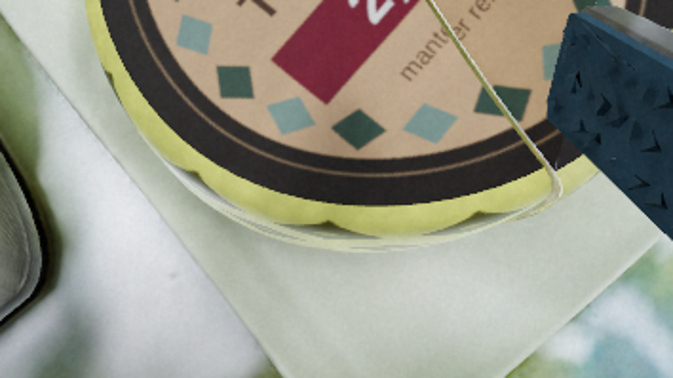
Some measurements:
[request] How far is pixel (599, 97) to the blue cheese wedge seen at (556, 192)? Report lengths in cm. Roughly is fine.
[reply] Around 10 centimetres, point to point.
[request] how far away is pixel (647, 245) from pixel (413, 375)
Report lengths in cm. Roughly is fine.
[reply] Straight line: 11 centimetres.
[request] Please report the distance between the lens and the blue cheese wedge seen at (556, 192). Report lengths in cm. Roughly is fine.
[reply] The depth is 19 centimetres.
[request] What's the range from the camera to pixel (314, 69)? Report lengths in cm. Roughly is fine.
[reply] Pixel (314, 69) sits about 18 centimetres away.
[request] Depth of pixel (571, 38) from the viewer? Report lengths in cm. Roughly is fine.
[reply] Close to 9 centimetres.
[request] distance from camera to pixel (242, 78)? Report lengths in cm. Roughly is fine.
[reply] The depth is 18 centimetres.
[request] Pixel (599, 97) — depth? Report lengths in cm. Roughly is fine.
[reply] About 9 centimetres.
